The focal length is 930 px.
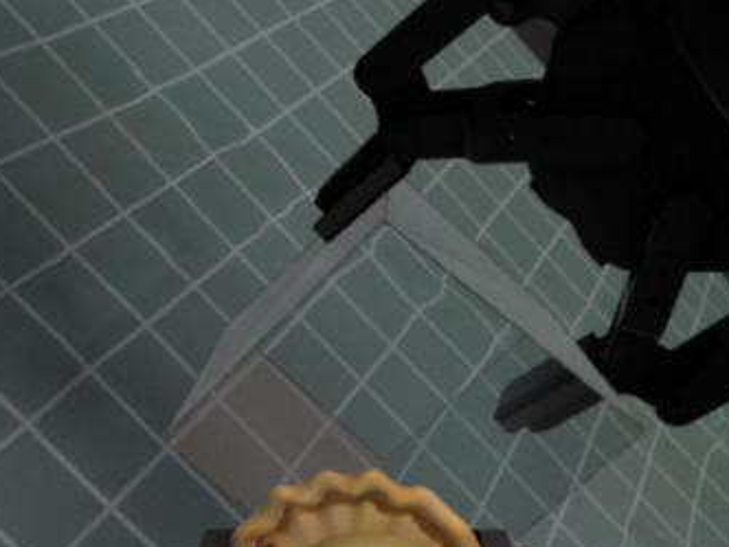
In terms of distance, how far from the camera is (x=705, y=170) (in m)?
0.24

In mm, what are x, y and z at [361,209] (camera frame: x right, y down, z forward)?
(-1, -18, 272)

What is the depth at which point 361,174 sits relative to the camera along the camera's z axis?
271mm

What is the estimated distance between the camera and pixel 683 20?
207 mm

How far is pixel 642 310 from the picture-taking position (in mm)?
252

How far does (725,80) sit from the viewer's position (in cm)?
20.1

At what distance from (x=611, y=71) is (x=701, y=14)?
30 mm

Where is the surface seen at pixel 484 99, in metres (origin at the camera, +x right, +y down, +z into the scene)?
(0.033, -0.047, 0.257)

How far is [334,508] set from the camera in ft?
0.51

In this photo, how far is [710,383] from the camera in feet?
0.86

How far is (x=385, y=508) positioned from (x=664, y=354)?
0.493 feet

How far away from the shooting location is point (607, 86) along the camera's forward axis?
0.23m

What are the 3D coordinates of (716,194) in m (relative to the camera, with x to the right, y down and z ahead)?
(0.090, -0.020, 0.237)

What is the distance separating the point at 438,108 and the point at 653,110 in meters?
0.06

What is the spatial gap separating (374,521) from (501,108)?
13.6cm

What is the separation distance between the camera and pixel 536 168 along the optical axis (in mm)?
250
